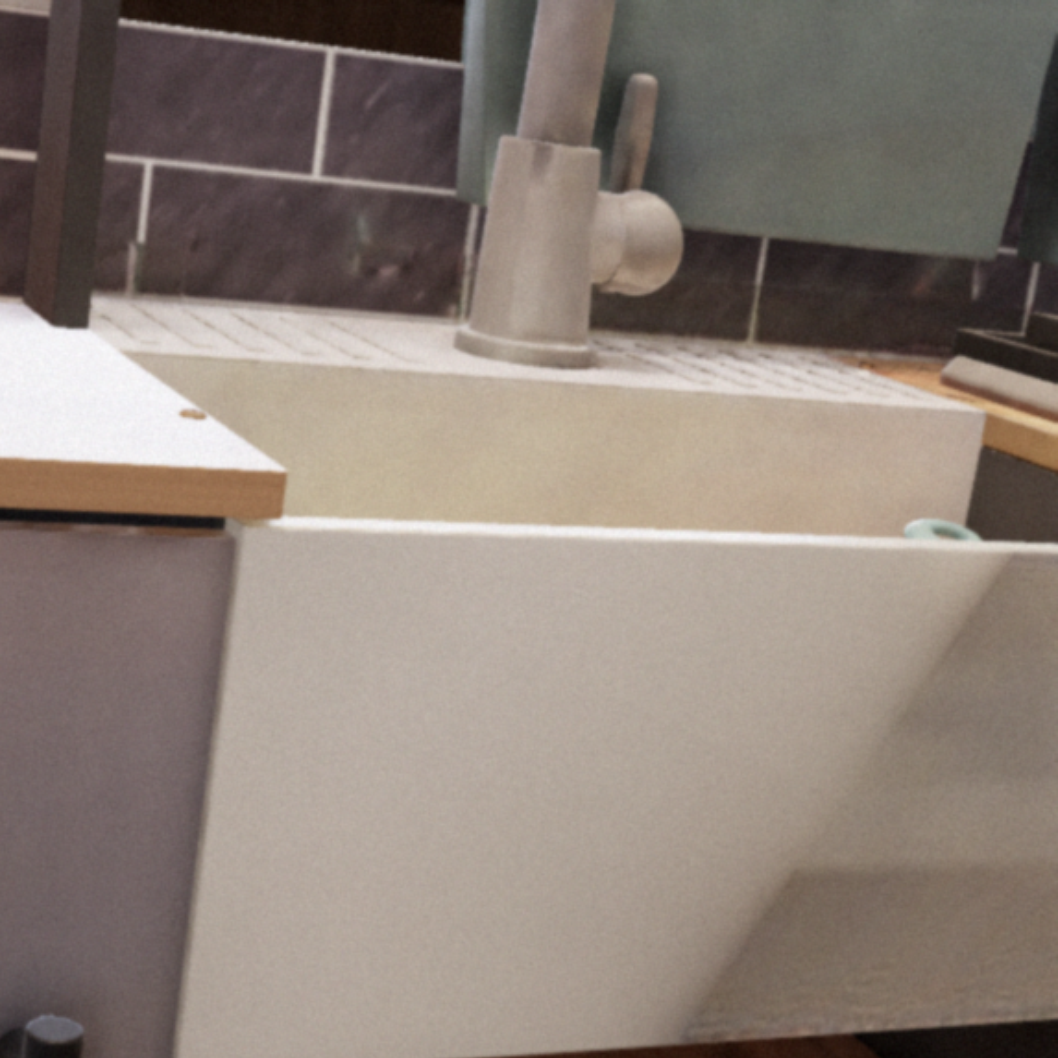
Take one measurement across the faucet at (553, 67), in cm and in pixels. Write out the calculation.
Actual size ≈ 2.5 cm
Endpoints: (528, 63), (602, 75)
Size in the image = √((602 − 528)² + (75 − 63)²) = 75 px
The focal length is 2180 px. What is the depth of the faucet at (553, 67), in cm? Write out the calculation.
Depth = focal length × actual size / size in the image = 2180 × 2.5 / 75 = 72.7 cm
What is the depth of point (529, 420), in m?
0.715
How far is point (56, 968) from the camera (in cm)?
53.2
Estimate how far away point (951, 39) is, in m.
0.825
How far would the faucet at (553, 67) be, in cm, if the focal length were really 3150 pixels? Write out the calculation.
Depth = focal length × actual size / size in the image = 3150 × 2.5 / 75 = 105.0 cm
